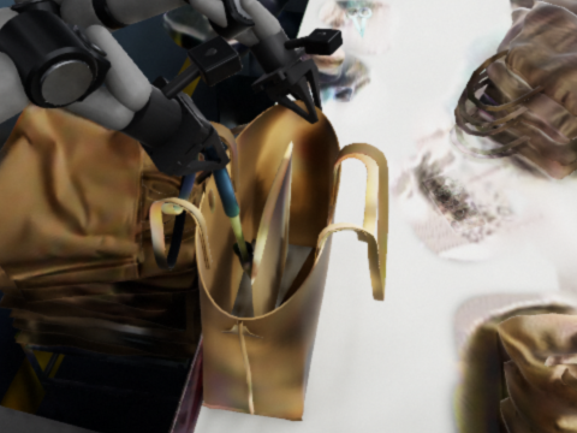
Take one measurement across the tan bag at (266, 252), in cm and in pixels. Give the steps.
Physical size ≈ 46.3 cm
Opposite edges: (258, 414), (275, 104)
Size in the image = sqrt((275 - 258)^2 + (414 - 104)^2) = 310 px
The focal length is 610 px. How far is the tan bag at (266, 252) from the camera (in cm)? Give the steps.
Distance from the camera = focal length * physical size / size in the image = 610 * 46.3 / 310 = 91.1 cm
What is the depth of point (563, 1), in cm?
161.2
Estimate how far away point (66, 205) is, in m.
1.27
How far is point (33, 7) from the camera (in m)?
0.88
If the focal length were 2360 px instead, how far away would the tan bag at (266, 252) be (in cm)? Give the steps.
Distance from the camera = focal length * physical size / size in the image = 2360 * 46.3 / 310 = 352.5 cm
